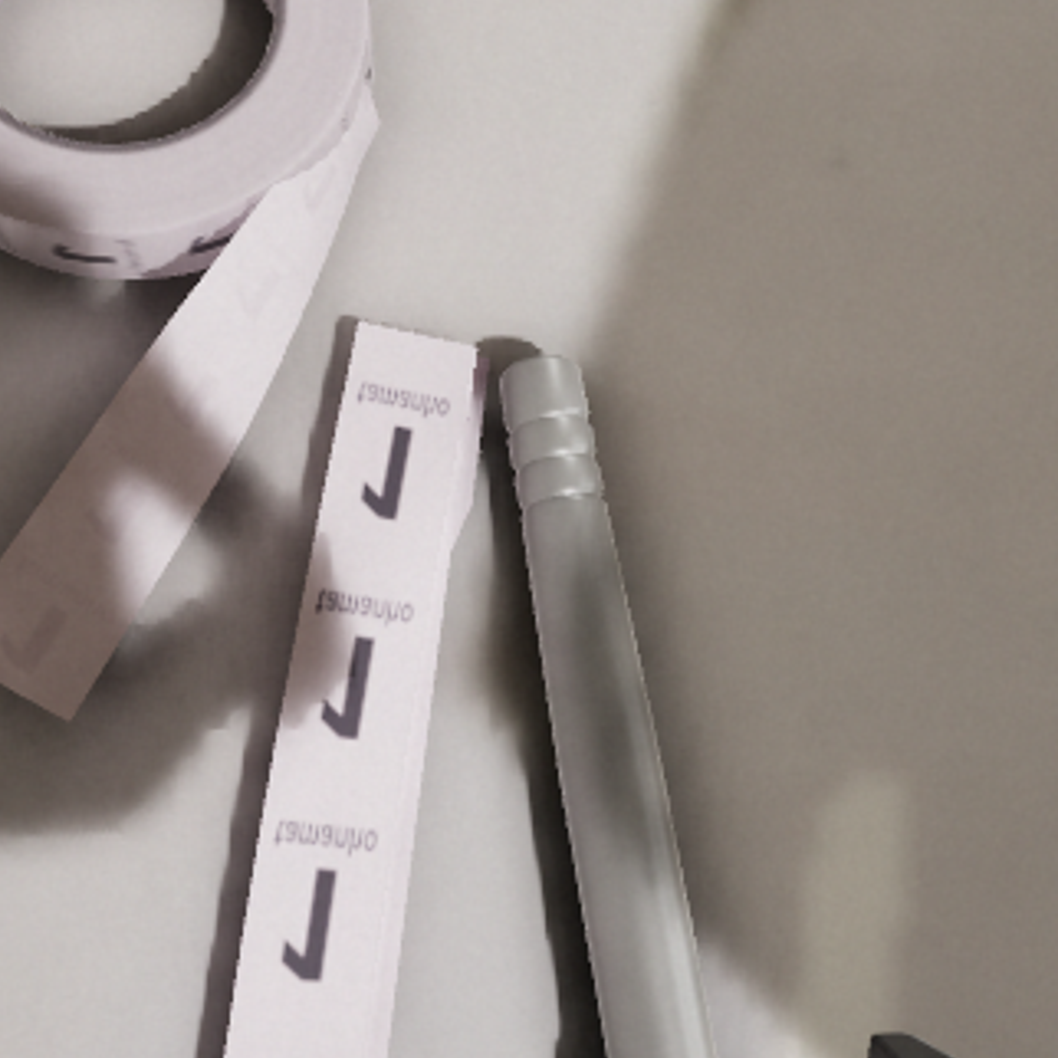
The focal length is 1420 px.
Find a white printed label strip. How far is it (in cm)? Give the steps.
Location: (303, 875)
Edge pixels: (276, 740), (423, 763)
Size in the image = sqrt((423 - 276)^2 + (763 - 740)^2) = 149 px
Real size: about 1.7 cm
Distance = focal length * real size / size in the image = 1420 * 1.7 / 149 = 16.2 cm
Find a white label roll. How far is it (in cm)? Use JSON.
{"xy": [126, 514], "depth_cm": 15.6}
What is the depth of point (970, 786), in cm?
17.9
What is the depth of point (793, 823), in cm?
17.4
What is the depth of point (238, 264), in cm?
16.9
